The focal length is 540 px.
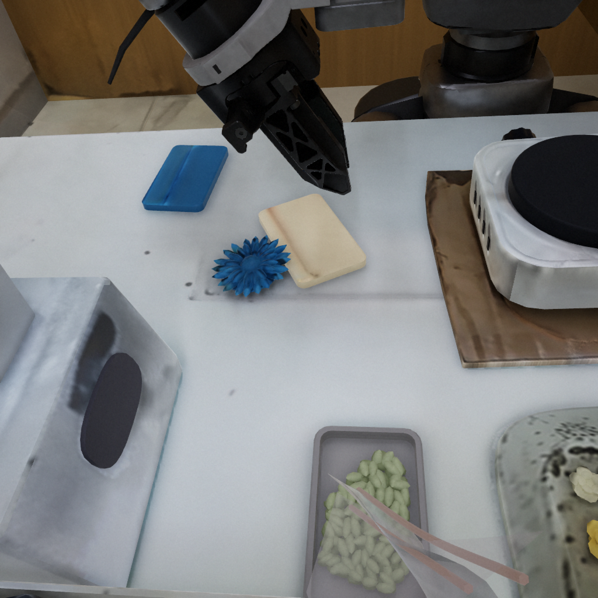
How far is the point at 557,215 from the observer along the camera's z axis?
31.8 cm

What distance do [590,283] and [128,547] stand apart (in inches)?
11.40

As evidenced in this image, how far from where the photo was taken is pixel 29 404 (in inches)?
9.36

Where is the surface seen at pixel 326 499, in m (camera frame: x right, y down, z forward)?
(0.014, 0.104, 0.278)

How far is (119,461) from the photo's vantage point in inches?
10.53

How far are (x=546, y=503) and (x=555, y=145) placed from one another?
23.7 centimetres

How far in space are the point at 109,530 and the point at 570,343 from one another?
0.909 feet

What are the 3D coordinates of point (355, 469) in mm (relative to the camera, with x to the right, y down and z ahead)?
(30, 91, 287)

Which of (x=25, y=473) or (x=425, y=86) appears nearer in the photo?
(x=25, y=473)

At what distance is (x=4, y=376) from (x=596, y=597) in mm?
277

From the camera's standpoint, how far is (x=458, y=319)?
13.62 inches

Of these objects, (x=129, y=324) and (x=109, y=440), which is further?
(x=129, y=324)

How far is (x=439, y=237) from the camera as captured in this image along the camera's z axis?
399 mm

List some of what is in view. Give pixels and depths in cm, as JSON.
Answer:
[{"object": "cream flower", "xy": [584, 482], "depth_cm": 25.0}, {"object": "cream slab", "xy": [319, 249], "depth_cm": 39.7}, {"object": "clear zip bag", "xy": [351, 544], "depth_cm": 17.5}, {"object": "blue slab", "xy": [195, 166], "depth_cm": 48.5}, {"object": "blue flower", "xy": [257, 256], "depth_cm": 38.9}]

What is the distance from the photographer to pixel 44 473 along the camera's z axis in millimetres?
224

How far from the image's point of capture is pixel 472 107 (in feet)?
1.840

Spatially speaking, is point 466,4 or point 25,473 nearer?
point 25,473

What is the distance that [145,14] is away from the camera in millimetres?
279
